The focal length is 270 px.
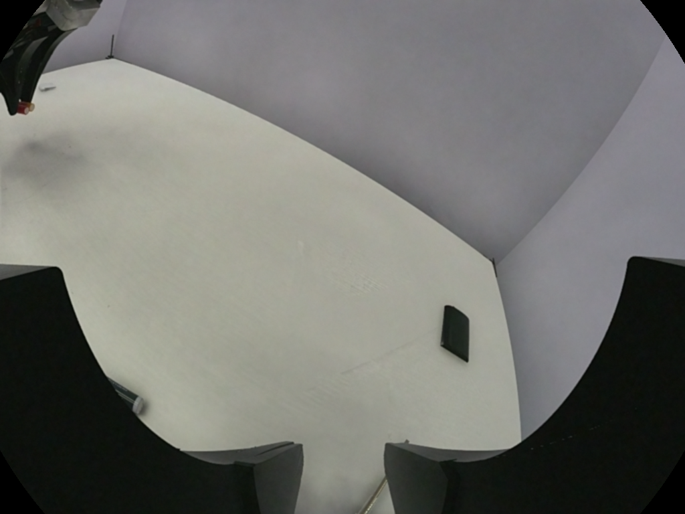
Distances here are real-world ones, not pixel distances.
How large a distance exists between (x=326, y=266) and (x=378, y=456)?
0.565ft

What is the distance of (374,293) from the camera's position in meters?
0.26

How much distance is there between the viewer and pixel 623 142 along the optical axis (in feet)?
0.82

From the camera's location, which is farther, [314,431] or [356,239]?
[356,239]

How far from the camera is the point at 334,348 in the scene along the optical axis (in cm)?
19.9

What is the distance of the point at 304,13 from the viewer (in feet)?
1.12

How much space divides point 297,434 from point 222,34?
25.84 inches

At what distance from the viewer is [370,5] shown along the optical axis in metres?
0.31

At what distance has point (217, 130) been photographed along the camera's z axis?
0.35 m

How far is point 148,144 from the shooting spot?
0.26m

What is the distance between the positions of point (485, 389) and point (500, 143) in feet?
1.27

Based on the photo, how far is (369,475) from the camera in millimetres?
137

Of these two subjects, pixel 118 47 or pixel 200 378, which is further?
pixel 118 47

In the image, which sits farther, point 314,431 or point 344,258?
point 344,258

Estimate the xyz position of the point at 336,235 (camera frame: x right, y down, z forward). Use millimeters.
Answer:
(-6, -23, 299)

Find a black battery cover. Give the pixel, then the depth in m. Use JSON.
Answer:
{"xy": [456, 338], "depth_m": 0.259}

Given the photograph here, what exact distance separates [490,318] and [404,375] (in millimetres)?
201

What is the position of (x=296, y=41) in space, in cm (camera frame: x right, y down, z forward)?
(-8.3, -38.8, 37.7)
